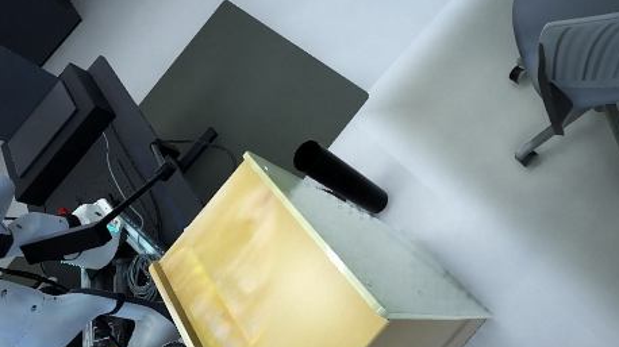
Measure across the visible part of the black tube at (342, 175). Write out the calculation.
Physical size ≈ 11.3 cm
Opposite edges: (332, 191), (349, 165)
Size in pixels = √((349 - 332)² + (191 - 165)²) = 31 px
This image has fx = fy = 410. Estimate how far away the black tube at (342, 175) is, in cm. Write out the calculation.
Distance = focal length · physical size / size in pixels = 410 · 11.3 / 31 = 149.5 cm
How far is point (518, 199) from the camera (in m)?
1.475
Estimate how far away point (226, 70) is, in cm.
242.8
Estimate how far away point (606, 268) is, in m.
1.290
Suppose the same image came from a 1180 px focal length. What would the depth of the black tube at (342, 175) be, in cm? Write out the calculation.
Distance = focal length · physical size / size in pixels = 1180 · 11.3 / 31 = 430.1 cm
